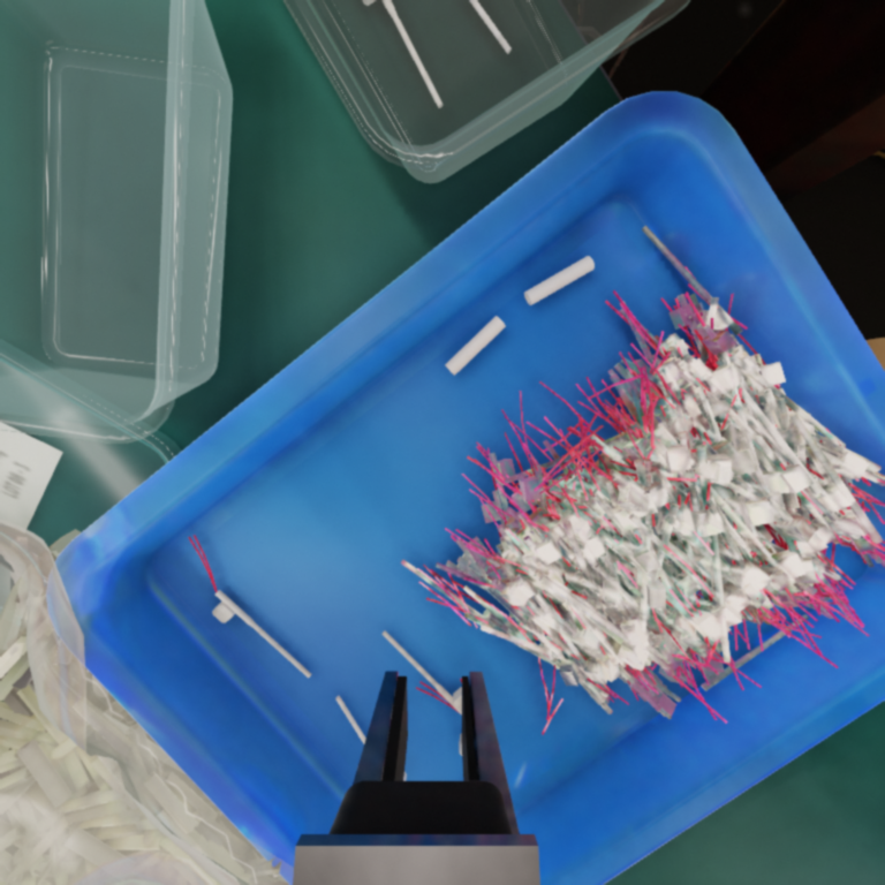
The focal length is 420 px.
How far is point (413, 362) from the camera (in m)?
0.190
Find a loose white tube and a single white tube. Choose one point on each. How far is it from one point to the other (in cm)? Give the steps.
Loose white tube: at (481, 342), depth ≈ 18.2 cm
Single white tube: at (553, 285), depth ≈ 17.9 cm
Gap across the image ≈ 3.9 cm
Depth gap = 18.2 - 17.9 = 0.3 cm
Distance = √(gap across the image² + depth gap²) = √(3.9² + 0.3²) = 3.9 cm
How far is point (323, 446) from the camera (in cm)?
19.5
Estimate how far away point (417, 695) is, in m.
0.210
